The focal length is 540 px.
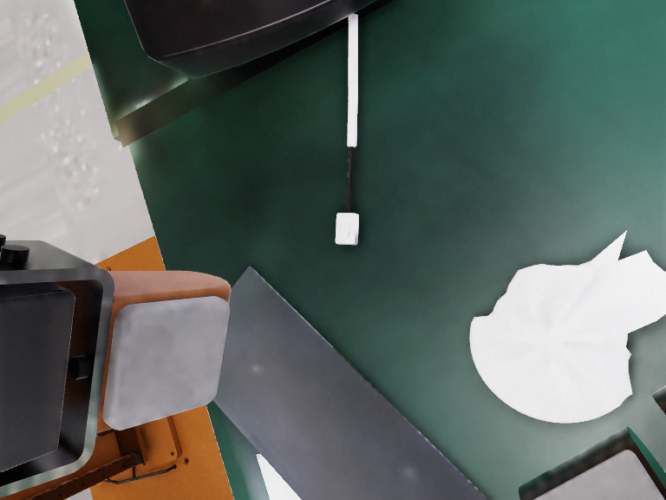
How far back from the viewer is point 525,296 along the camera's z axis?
0.944 ft

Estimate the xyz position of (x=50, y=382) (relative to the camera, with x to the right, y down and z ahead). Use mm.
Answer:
(-45, 21, 86)

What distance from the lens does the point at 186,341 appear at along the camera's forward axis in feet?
0.333

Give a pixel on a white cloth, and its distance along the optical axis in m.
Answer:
(573, 323), 0.278 m

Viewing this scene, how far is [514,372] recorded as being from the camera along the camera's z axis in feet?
0.943

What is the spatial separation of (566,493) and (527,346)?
0.177 meters

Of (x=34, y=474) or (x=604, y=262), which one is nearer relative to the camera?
(x=34, y=474)

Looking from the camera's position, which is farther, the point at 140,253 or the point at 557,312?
the point at 140,253

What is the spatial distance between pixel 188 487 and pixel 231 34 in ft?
2.693

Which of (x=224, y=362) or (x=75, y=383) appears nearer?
(x=75, y=383)

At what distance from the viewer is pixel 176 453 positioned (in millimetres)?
900

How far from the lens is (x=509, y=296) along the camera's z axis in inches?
11.51

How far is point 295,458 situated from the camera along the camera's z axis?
32.6cm

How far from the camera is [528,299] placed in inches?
11.30

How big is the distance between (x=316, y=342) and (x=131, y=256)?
737 millimetres

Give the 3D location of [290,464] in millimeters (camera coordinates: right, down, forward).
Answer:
(-26, 129, 326)

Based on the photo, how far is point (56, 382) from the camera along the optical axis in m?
0.087
